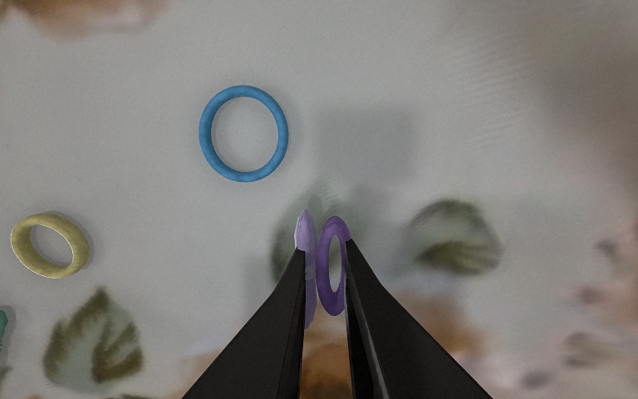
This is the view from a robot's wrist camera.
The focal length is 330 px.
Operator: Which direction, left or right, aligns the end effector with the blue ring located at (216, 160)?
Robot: left
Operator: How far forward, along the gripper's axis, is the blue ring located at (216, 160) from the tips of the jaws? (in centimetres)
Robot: about 3.3 centimeters
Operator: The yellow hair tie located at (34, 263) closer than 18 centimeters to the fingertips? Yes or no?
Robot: yes
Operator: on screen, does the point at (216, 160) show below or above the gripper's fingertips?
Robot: above
